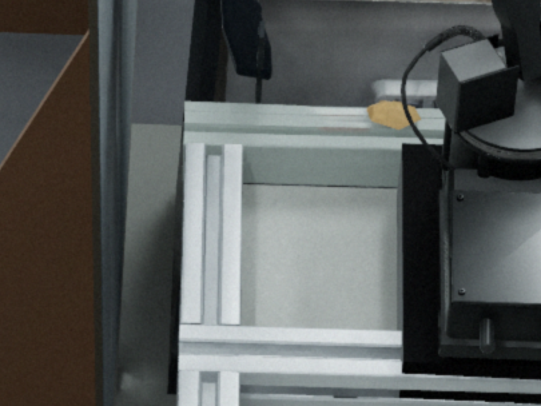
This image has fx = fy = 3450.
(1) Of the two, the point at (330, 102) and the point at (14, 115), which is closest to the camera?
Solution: point at (330, 102)
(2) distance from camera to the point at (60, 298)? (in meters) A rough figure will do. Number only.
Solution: 2.6
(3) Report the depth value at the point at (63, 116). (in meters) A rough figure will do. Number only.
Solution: 2.5
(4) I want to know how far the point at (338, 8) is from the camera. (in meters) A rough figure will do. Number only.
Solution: 2.5
